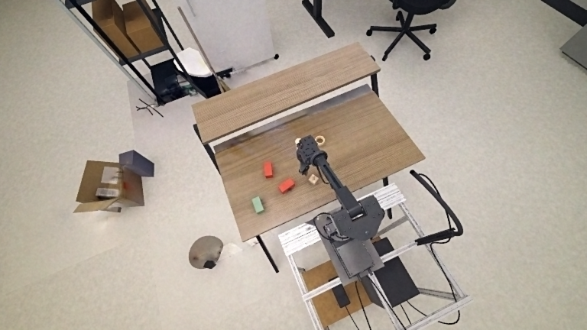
depth to the spot at pixel 351,134: 101.6 cm
farther from lens, the spot at pixel 342,299 or the spot at pixel 274,103: the spot at pixel 342,299
camera range to the spot at pixel 313,298: 124.4 cm
